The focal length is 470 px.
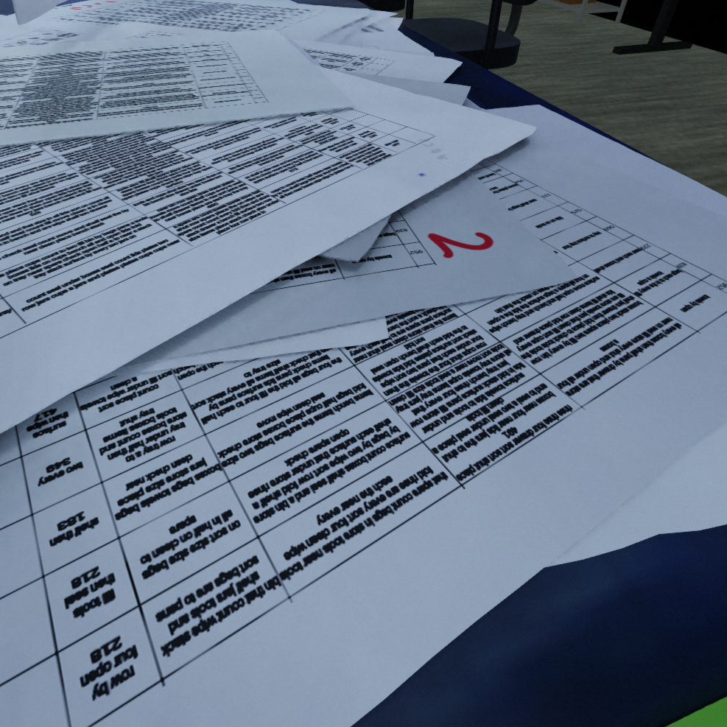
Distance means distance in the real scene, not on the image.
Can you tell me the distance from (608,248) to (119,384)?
0.18 meters

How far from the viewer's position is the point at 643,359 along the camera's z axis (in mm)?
141

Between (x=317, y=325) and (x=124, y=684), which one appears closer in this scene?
(x=124, y=684)

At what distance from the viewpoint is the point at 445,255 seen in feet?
0.57

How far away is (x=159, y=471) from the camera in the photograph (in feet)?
0.36

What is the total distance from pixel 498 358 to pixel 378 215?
7.7 centimetres

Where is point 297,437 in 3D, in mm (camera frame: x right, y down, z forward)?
(-17, 19, 119)

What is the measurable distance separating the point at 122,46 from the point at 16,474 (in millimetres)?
379

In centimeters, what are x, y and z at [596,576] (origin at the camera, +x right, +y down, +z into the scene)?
(4.8, 4.4, 9.7)

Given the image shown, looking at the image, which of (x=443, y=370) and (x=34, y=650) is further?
(x=443, y=370)

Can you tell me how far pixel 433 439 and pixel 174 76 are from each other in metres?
0.31

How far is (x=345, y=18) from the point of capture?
0.47 m

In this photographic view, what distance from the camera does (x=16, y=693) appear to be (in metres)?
0.08

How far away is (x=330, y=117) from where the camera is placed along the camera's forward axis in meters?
0.26

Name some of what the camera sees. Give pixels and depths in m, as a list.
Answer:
- white table sheet [89, 301]: 0.141 m

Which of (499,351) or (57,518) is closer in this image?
(57,518)

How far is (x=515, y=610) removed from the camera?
9.2 cm

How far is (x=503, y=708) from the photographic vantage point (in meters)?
0.08
